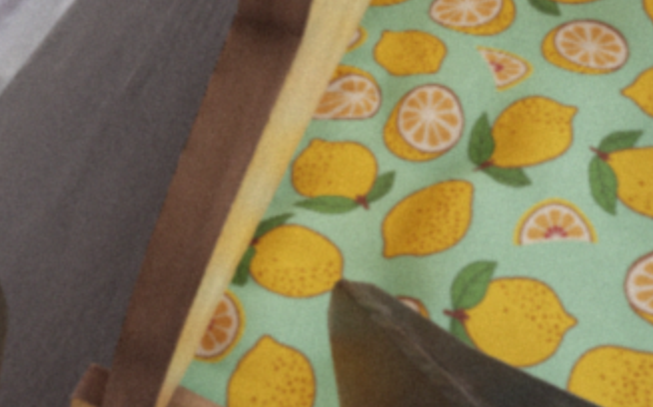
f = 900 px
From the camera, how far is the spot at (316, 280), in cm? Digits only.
20.4
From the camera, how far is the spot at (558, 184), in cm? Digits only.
21.2
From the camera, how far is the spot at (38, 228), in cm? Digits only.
31.7
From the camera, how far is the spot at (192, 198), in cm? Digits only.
12.6
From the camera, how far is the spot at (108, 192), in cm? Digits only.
33.7
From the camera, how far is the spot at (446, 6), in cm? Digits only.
25.7
